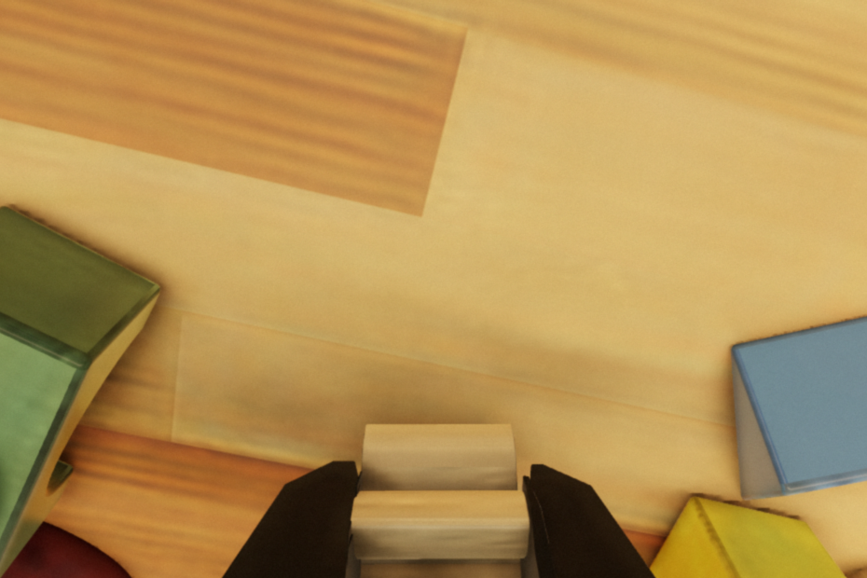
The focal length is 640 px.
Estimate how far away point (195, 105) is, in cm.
10.5
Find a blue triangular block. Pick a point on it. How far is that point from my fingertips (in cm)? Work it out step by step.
Where the fingertips would meet: at (442, 513), depth ≈ 10.3 cm
Blue triangular block: at (825, 374), depth ≈ 11.8 cm
Forward = object depth - fingertip depth = 11.8 - 10.3 = 1.5 cm
Right of the fingertips ≈ 7.1 cm
Down from the fingertips ≈ -2.1 cm
Straight-line distance = √(forward² + right² + down²) = √(1.5² + 7.1² + (-2.1)²) = 7.6 cm
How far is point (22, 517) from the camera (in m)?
0.11
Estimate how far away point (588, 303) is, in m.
0.12
